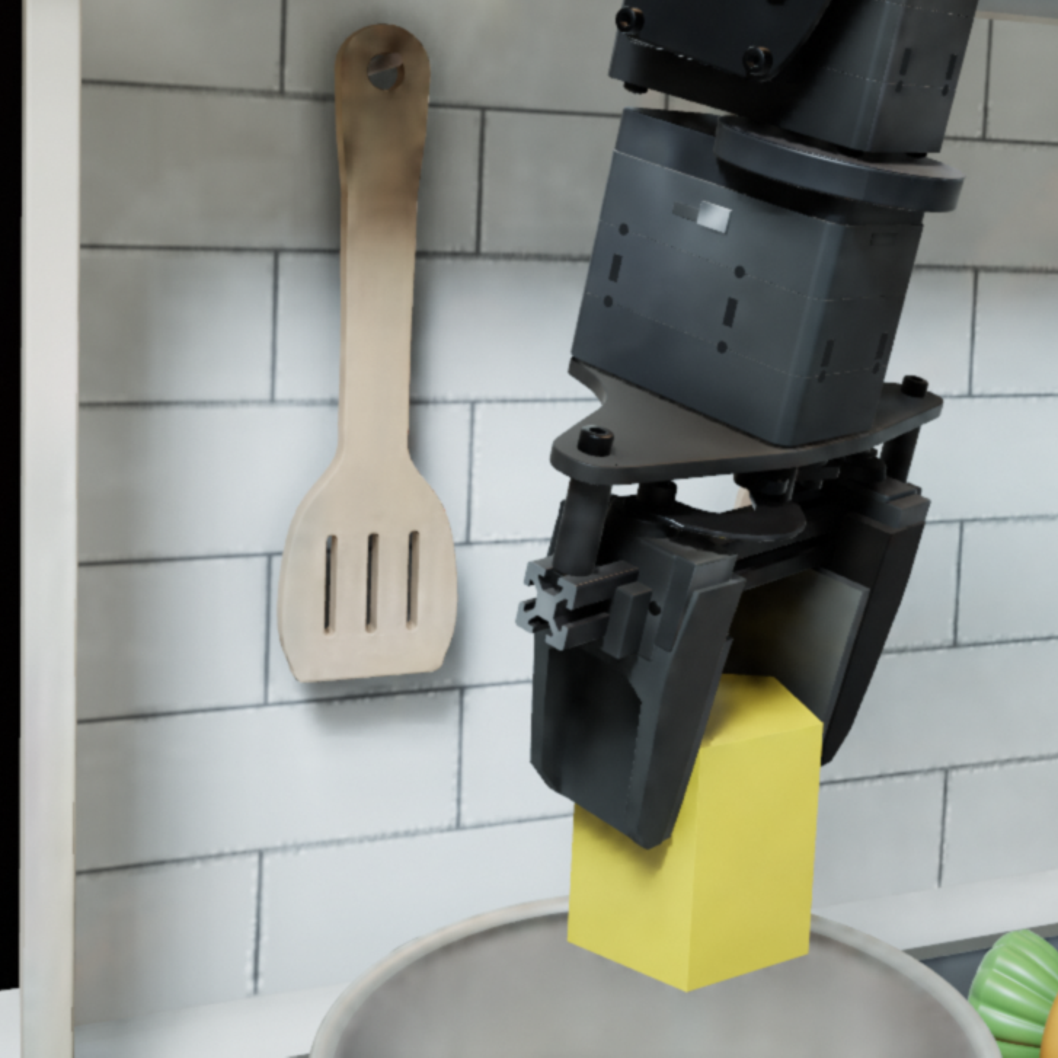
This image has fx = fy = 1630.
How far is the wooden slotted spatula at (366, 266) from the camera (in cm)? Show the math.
Actual size ≈ 15.3 cm
Opposite edges: (366, 26), (366, 678)
Size in the image = 678 - 26 = 652 px
Depth = focal length · actual size / size in the image = 1630 · 15.3 / 652 = 38.2 cm
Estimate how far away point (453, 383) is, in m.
0.412
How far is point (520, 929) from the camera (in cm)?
33.7
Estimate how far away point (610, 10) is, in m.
0.420
